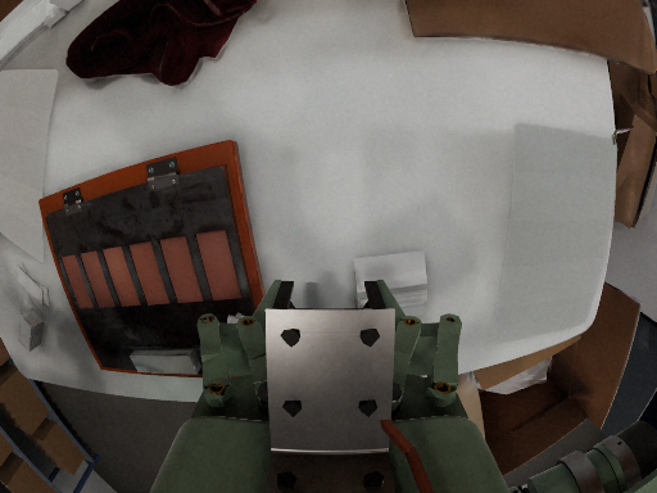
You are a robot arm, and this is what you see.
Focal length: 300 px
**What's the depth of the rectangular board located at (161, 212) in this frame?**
approx. 10.8 inches

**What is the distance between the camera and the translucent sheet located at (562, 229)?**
approx. 11.5 inches

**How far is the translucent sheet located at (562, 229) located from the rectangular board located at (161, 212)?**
approx. 18.3 inches

